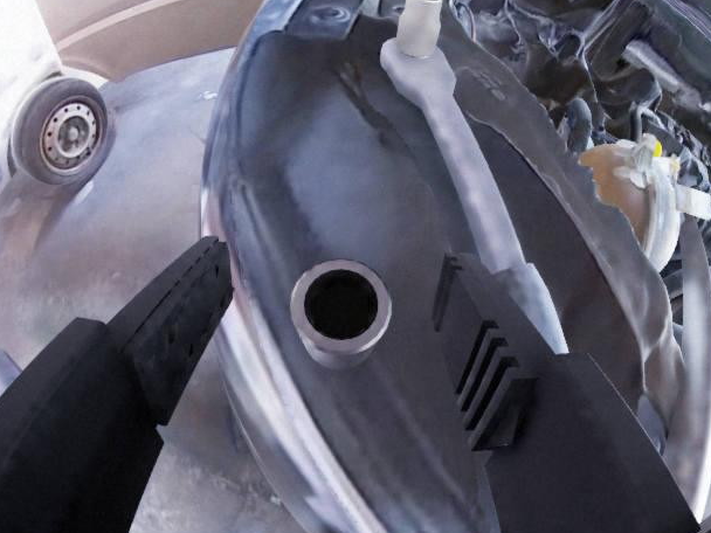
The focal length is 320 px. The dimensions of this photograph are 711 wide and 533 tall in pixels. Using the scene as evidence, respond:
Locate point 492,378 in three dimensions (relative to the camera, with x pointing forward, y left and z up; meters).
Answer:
(0.039, -0.018, -0.015)

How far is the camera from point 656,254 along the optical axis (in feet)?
0.60

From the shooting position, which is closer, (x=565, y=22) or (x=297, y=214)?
(x=297, y=214)

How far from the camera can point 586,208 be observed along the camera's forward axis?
147 mm

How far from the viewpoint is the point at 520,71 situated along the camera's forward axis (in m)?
0.42

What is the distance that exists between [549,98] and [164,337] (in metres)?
0.62

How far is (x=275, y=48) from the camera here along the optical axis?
6.39 inches

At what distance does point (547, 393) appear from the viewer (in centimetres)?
3.1

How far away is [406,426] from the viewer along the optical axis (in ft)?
0.36

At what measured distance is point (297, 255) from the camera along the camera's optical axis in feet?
0.42

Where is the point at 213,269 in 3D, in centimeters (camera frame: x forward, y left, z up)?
(5.8, 2.7, 0.0)

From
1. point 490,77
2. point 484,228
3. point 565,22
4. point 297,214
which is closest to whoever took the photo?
point 484,228

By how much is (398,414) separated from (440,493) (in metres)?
0.04

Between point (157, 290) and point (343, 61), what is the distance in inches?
6.97

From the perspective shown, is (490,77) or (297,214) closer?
(297,214)

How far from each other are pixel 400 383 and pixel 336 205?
3.02 inches

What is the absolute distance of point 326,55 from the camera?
16.5 cm
